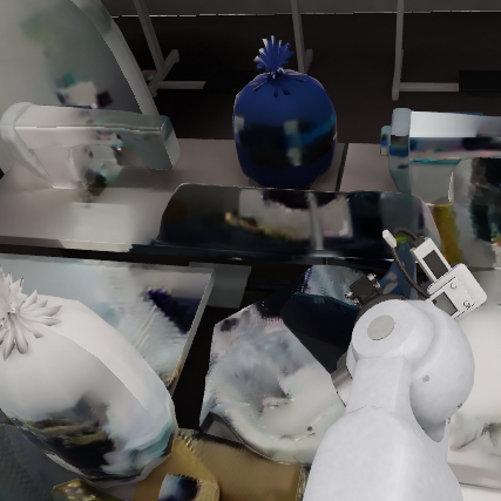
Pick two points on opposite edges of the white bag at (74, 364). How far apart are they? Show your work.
Actual span ≈ 23.3 cm
Opposite edges: (15, 424), (112, 327)
Span in the image = √((112 - 15)² + (424 - 327)²) = 137 px
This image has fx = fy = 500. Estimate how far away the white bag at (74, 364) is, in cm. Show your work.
Depth = focal length · actual span / span in the image = 500 · 23.3 / 137 = 85.0 cm
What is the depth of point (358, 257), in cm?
131.6
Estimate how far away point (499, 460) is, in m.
0.962
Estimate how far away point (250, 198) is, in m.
1.303
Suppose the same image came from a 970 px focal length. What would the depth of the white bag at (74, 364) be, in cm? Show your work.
Depth = focal length · actual span / span in the image = 970 · 23.3 / 137 = 165.0 cm
